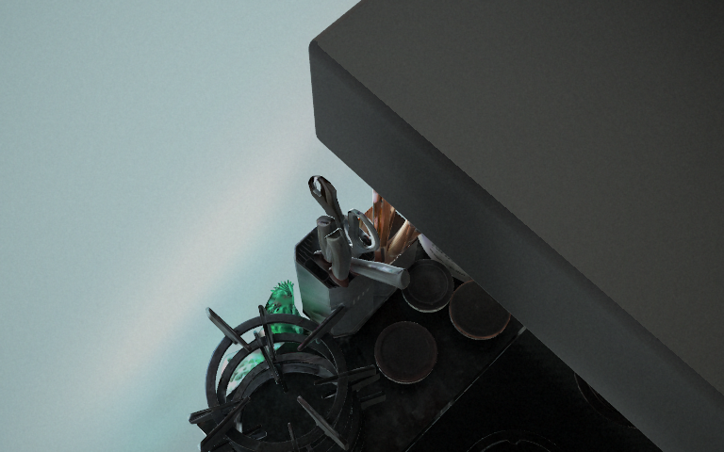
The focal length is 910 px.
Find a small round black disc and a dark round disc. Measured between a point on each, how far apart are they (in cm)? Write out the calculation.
Small round black disc: at (436, 294), depth ≈ 117.0 cm
Dark round disc: at (407, 359), depth ≈ 114.1 cm
Offset across the image ≈ 8.9 cm
Depth offset = 117.0 - 114.1 = 2.9 cm
Total distance = √(offset across the image² + depth offset²) = √(8.9² + 2.9²) = 9.4 cm
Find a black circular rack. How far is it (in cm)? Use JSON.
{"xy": [229, 427], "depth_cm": 102.9}
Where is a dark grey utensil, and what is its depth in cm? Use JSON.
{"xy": [332, 210], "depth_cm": 96.2}
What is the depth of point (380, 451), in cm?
113.2
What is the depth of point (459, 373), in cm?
117.2
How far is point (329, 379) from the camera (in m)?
1.06
